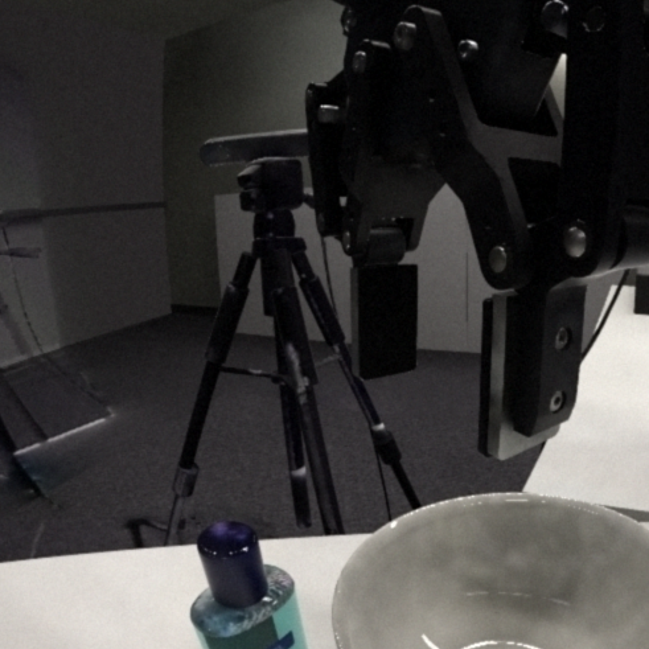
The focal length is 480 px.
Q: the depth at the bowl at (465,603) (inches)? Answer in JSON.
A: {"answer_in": 8.9}
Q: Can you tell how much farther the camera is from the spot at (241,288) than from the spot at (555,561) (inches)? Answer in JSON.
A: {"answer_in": 14.3}
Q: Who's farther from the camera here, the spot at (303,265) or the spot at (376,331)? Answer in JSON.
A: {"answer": "spot at (303,265)"}
